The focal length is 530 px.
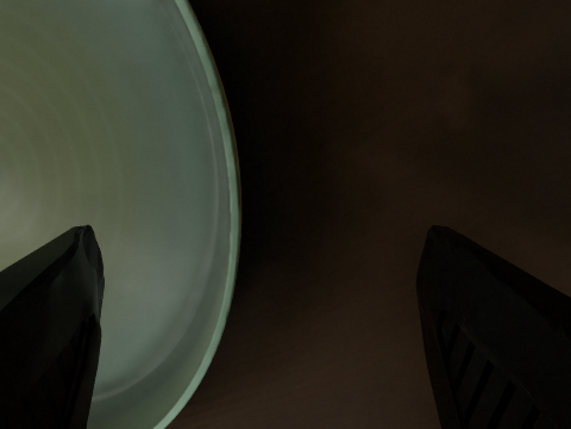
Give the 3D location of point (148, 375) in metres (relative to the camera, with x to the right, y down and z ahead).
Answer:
(-0.041, 0.048, 0.156)

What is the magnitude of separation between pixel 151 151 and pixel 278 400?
7.8cm

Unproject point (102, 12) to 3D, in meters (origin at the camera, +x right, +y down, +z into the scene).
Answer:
(-0.046, -0.051, 0.132)

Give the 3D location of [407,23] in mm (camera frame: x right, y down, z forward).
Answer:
(26, -41, 117)

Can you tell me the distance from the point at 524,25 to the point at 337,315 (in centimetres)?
7.8

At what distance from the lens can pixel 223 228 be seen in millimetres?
136

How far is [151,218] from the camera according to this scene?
14.3cm

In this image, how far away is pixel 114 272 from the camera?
0.151 meters

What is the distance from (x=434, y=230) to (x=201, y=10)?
7.9 centimetres

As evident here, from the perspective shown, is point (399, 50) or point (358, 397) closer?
point (399, 50)

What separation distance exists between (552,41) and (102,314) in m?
0.134

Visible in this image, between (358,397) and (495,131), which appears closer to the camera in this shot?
(495,131)

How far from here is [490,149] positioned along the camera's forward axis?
0.119 m

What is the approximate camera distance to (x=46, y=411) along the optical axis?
0.232 feet

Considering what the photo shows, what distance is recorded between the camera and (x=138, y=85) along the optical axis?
134 mm

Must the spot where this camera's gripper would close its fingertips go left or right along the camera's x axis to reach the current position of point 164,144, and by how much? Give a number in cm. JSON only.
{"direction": "left", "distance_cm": 2.7}

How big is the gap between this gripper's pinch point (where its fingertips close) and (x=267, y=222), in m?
0.043

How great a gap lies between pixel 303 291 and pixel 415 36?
0.067 metres

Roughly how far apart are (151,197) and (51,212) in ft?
0.115

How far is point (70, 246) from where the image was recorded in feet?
0.255

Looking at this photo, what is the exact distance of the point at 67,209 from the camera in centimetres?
15.0

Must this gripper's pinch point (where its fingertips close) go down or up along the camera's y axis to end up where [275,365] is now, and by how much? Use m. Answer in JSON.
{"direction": "down", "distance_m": 0.036}

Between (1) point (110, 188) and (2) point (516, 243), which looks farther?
(1) point (110, 188)

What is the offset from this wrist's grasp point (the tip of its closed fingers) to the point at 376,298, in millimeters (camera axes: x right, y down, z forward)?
(27, 15, 40)

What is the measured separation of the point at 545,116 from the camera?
114 millimetres
